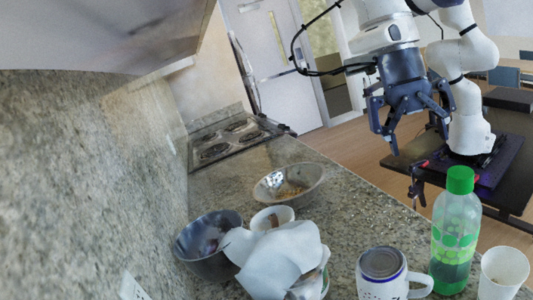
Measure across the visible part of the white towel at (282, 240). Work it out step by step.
Actual size ~ 18.4 cm
Endpoints: (237, 280), (308, 219)
Size in pixels = sqrt((308 - 237)**2 + (280 - 219)**2) = 94 px
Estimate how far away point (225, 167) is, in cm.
134.3
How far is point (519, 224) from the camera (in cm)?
134.8
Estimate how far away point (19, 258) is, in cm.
14.0
